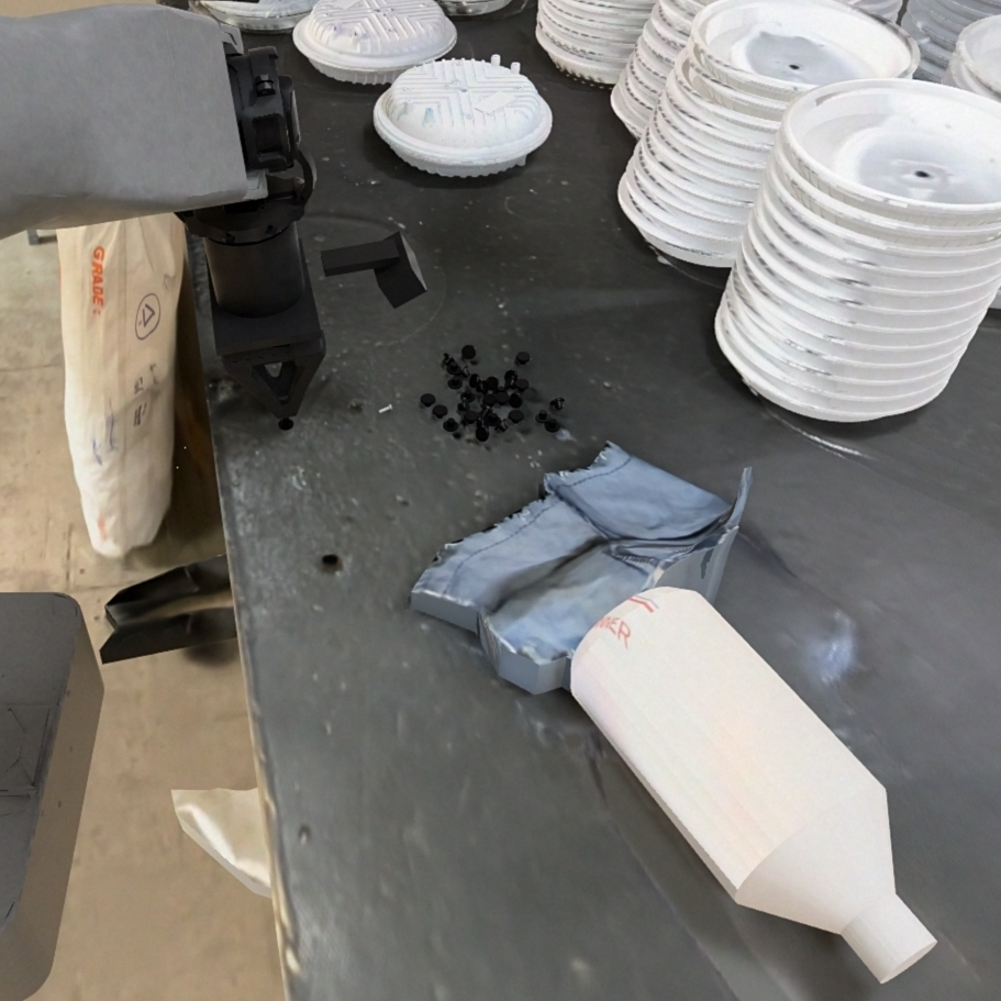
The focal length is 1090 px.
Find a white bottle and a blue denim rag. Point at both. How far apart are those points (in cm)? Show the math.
White bottle: pixel (721, 791), depth ≈ 50.0 cm
Blue denim rag: pixel (613, 505), depth ≈ 70.7 cm
Difference in the image plane ≈ 12.6 cm
Depth difference = 70.7 - 50.0 = 20.7 cm
Straight-line distance = √(difference in the image plane² + depth difference²) = √(12.6² + 20.7²) = 24.2 cm
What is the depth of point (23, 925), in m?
1.262
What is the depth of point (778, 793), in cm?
48.7
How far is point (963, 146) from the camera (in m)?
0.732
